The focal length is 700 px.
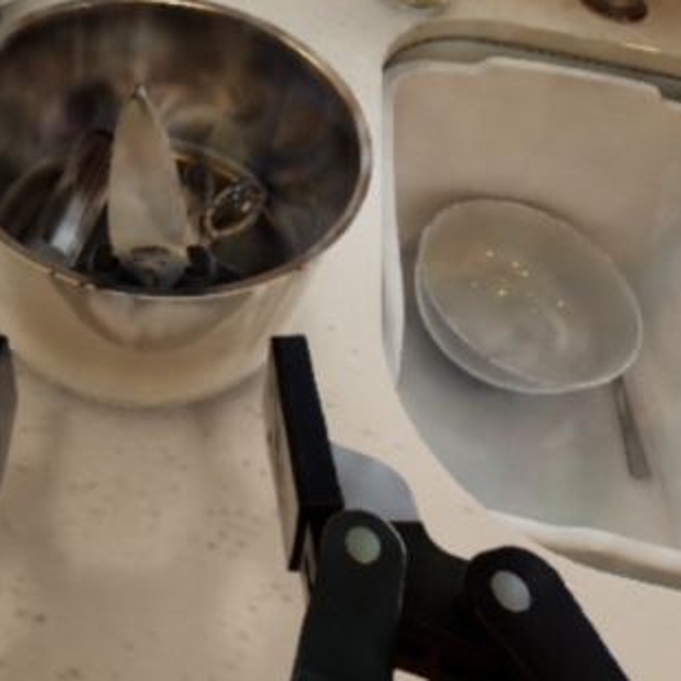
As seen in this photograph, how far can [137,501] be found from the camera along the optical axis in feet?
0.967

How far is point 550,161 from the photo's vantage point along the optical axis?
63.4 centimetres

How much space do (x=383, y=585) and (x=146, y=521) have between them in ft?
0.680

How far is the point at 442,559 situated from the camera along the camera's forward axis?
0.118m

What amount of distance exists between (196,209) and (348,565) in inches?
11.28

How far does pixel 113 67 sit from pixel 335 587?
0.295 metres

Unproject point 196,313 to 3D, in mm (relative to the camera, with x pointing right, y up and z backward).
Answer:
(-51, 10, -244)

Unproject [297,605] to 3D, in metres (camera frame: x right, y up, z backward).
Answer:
(-0.022, -0.096, -0.298)

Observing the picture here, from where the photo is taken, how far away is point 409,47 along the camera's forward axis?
0.542 metres

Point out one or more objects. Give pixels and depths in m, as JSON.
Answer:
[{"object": "dish", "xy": [541, 286], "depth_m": 0.683}, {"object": "silver pot", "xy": [240, 124], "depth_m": 0.356}]

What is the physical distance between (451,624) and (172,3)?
0.287 m

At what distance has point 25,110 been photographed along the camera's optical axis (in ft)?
0.989

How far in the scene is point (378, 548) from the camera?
11.1 cm

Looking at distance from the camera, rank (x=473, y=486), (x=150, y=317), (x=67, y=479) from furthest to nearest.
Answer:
(x=473, y=486) > (x=67, y=479) > (x=150, y=317)

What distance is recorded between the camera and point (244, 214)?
0.367 m

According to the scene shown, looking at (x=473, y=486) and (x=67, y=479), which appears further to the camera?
(x=473, y=486)

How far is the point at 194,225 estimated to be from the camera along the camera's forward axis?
35.4cm
